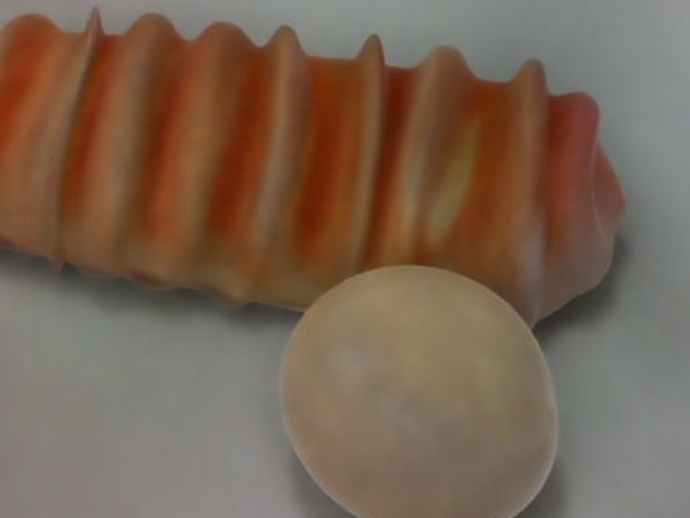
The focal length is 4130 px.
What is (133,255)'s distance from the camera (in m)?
0.895

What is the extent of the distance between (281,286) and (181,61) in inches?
2.14

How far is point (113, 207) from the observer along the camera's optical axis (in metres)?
0.886

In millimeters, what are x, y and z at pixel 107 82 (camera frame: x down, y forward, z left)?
(-38, 894, 51)

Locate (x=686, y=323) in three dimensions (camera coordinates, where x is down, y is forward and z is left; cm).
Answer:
(1.4, 90.9, -7.5)

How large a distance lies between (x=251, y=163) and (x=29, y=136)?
4.8cm

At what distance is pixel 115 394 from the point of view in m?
0.892

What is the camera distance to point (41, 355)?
897 mm

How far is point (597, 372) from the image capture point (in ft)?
2.955

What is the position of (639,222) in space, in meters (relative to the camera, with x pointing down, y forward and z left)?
(-0.008, 0.925, -0.066)

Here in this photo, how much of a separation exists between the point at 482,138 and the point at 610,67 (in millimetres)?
64

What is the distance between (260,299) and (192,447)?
0.039 metres

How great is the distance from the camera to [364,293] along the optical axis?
2.817 ft

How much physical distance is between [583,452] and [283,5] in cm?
13.9

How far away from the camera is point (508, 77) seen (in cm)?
94.8

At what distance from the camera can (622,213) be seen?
2.985 ft

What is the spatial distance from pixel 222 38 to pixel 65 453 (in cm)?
9.8

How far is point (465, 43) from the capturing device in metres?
0.954
